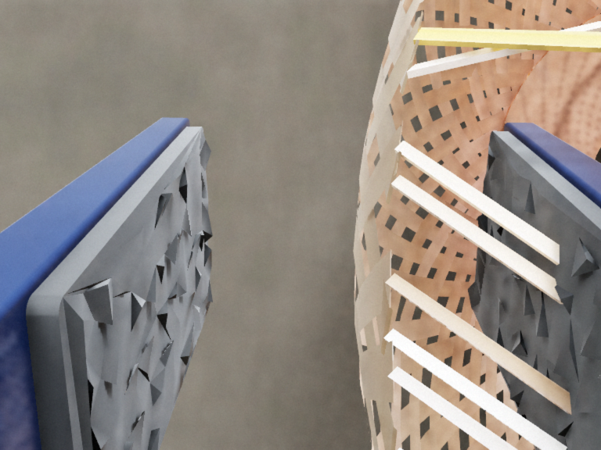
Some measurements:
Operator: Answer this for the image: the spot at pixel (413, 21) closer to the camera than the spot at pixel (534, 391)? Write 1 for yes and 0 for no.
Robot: 0
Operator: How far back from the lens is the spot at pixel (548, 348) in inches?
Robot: around 2.4 inches
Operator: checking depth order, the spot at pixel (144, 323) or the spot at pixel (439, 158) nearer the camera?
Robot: the spot at pixel (144, 323)
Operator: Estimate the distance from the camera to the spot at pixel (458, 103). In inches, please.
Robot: around 6.6 inches
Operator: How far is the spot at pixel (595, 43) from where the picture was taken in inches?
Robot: around 2.5 inches
